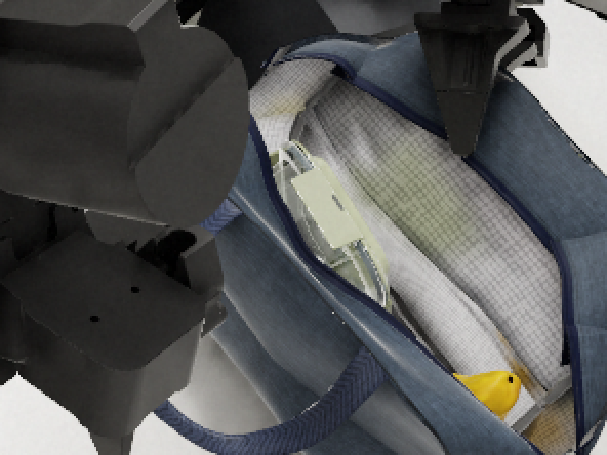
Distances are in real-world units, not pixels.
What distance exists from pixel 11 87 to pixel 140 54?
0.145 ft

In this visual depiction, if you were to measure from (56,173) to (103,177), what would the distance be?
0.058 ft

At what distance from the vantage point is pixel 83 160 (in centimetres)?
34.4

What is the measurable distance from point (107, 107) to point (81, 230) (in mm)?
101

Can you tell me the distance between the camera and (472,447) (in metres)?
0.592

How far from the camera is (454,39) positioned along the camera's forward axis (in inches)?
27.48

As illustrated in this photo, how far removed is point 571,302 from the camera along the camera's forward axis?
67.2 cm

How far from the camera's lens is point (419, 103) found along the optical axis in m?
0.711

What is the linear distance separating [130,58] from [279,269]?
0.278 m

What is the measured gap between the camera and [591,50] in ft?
3.343

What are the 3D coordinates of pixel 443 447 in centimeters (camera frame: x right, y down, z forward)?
(6.5, 10.2, 58.7)

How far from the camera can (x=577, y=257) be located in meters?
0.682

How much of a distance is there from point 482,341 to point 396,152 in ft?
0.395

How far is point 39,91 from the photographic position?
1.142ft

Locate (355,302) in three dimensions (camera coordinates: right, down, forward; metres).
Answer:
(0.026, 0.037, 0.632)

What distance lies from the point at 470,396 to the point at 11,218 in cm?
28.4

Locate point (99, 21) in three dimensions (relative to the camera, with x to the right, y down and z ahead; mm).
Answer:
(-54, -54, 334)

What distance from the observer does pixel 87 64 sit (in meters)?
0.343
